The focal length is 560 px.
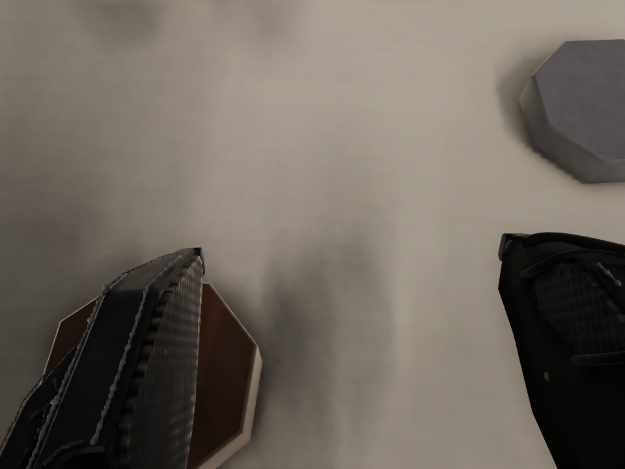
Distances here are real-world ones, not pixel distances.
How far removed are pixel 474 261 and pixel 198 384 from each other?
3.10 inches

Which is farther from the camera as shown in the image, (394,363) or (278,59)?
(278,59)

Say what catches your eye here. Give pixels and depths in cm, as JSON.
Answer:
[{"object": "grey octagonal block", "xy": [624, 124], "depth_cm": 15.5}]

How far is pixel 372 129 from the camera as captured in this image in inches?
6.62

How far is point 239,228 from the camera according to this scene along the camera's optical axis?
6.02 inches

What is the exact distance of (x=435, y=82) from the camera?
6.94 inches

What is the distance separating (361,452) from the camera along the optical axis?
0.422ft

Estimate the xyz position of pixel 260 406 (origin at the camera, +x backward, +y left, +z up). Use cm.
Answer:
(-13.3, 1.2, -4.1)

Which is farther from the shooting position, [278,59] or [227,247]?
[278,59]

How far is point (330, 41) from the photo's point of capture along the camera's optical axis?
18.3 centimetres

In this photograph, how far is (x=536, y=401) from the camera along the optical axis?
0.090 meters

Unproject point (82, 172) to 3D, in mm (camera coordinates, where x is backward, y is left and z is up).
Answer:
(-160, 66, 18)

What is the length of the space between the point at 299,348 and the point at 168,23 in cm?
11.8

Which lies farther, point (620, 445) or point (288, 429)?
point (288, 429)

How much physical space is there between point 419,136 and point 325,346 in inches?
2.75

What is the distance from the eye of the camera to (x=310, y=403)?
13.3cm

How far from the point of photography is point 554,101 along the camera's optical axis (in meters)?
0.158

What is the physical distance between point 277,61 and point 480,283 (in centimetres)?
9.4
